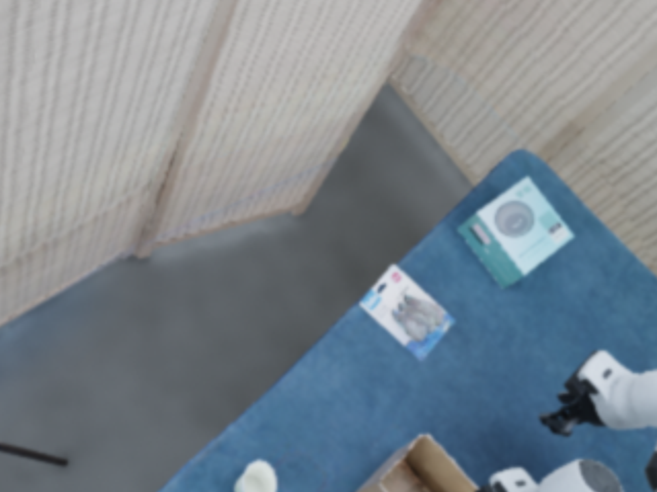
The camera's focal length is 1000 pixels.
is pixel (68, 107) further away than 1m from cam yes
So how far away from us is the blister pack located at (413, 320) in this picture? 2.03m
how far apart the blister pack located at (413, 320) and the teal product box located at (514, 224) 0.30m
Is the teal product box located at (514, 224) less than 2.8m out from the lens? yes
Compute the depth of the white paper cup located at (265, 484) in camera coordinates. 1.82m
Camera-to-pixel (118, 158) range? 1.95m
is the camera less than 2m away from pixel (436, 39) no
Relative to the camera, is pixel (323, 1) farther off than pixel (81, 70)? yes
